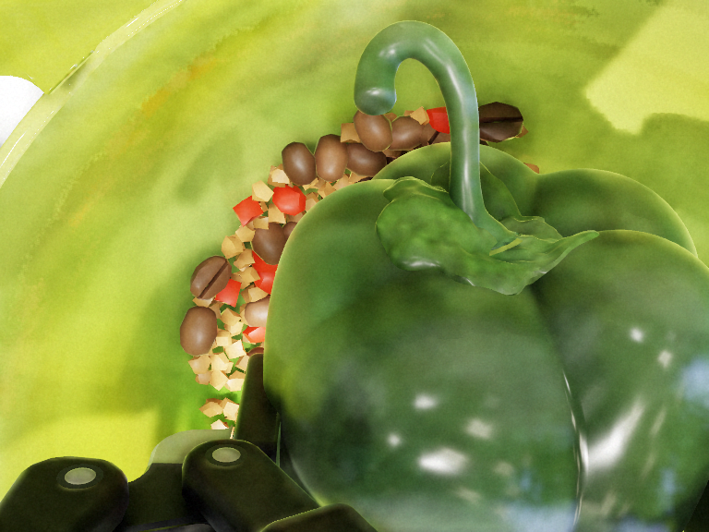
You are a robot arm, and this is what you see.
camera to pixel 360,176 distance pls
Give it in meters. 0.198
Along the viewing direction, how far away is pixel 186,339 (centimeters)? 19.6
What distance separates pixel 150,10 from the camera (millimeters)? 110
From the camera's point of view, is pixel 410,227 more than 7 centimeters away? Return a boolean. true
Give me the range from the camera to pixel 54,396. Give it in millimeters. 176
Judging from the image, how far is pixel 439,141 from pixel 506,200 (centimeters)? 4.4
